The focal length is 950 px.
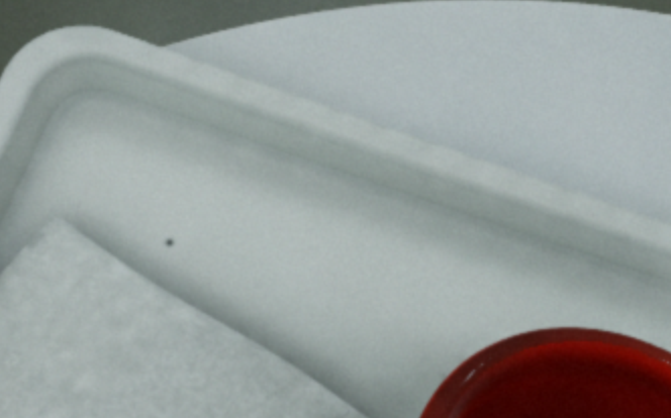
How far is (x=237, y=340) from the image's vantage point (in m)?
0.336

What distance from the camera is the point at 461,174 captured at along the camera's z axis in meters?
0.365

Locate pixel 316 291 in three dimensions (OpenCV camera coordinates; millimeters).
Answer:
(-7, 32, 366)

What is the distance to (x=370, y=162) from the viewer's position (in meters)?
0.372

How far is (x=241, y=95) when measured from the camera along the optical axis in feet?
1.208

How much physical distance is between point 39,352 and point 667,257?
0.775ft

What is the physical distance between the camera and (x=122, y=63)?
0.371 m

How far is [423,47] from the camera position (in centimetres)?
42.4

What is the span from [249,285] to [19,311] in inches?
3.26

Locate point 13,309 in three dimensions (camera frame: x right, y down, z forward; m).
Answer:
(-0.111, 0.035, 0.332)

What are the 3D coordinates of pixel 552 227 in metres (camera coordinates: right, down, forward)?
(0.086, 0.007, 0.370)

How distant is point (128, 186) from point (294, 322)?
0.084m

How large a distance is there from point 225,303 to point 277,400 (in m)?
0.052

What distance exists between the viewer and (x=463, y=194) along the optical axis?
370mm

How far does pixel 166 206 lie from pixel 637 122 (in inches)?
8.25

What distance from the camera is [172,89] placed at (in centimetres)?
37.3

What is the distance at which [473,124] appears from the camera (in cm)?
41.1

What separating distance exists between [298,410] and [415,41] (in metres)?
0.183
